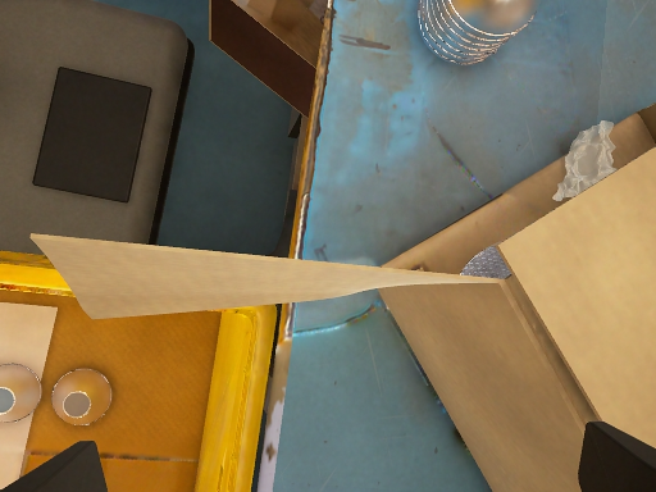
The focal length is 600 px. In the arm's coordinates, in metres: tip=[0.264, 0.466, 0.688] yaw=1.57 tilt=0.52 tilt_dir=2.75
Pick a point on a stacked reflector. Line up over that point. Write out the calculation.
Stacked reflector: pixel (463, 27)
Spot straight below the gripper: (227, 316)
Error right in the image ≈ 0.153 m
Error up in the image ≈ 0.203 m
Image right, in the arm's axes = (cos(yaw), sin(yaw)) = (cos(1.57), sin(1.57)) = (0.001, 1.000)
Image up, in the arm's axes = (-sin(yaw), cos(yaw)) = (-1.000, 0.001)
Move = error right × image right + error up × image up = 0.153 × (0.001, 1.000) + 0.203 × (-1.000, 0.001) = (-0.203, 0.153) m
Target = tip + move = (0.264, 0.466) + (-0.203, 0.153) = (0.061, 0.619) m
Length of the move = √((-0.203)² + 0.153²) = 0.254 m
Lined up before moving (within 0.02 m)? 0.254 ≥ 0.02, so no
